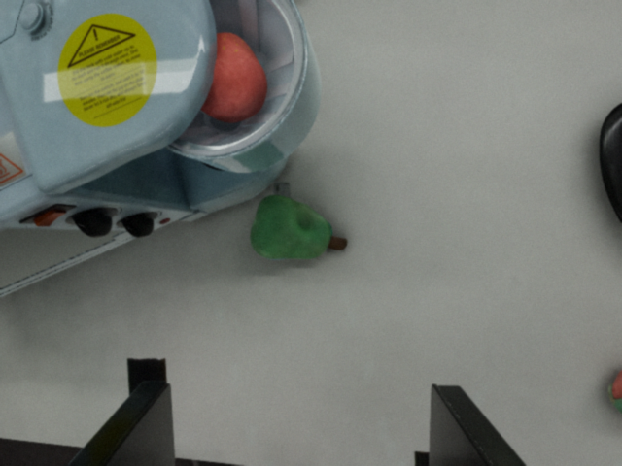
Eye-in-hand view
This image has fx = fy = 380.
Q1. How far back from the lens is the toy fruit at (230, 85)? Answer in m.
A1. 0.218 meters

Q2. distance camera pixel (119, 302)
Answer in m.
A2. 0.449 meters

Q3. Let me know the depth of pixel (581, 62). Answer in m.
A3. 0.354 meters

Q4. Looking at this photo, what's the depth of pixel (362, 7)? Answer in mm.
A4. 396 millimeters

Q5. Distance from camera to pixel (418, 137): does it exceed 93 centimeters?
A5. No

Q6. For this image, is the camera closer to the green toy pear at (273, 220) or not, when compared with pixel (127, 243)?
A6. Yes

